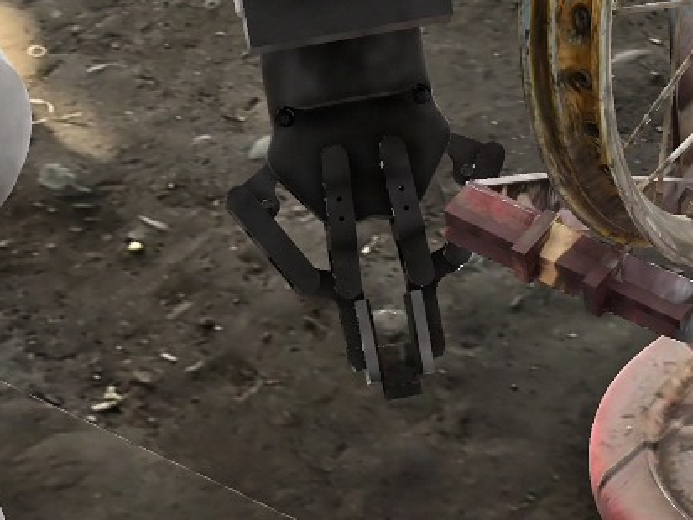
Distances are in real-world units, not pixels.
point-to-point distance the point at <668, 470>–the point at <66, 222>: 1.2 feet.
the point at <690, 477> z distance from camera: 6.1 feet.
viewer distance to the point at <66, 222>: 6.7 feet.
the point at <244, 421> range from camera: 6.3 feet.
